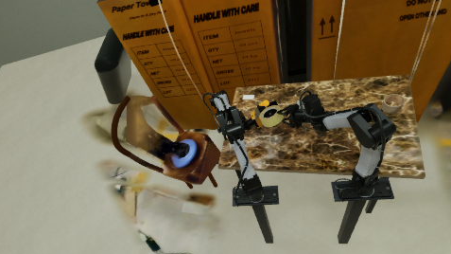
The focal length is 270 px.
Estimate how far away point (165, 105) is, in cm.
243.6
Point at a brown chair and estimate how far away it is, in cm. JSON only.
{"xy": [145, 140], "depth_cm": 210.9}
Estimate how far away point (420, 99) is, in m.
1.82
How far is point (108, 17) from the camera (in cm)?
179.3
